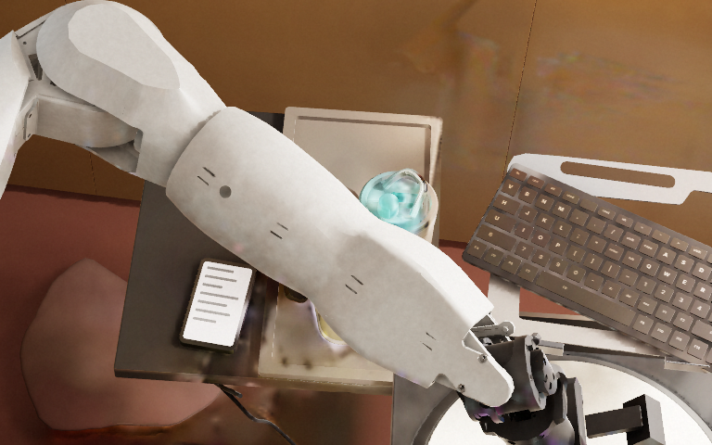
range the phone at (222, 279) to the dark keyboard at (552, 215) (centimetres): 60
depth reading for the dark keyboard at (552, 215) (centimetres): 159
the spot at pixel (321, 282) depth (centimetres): 130
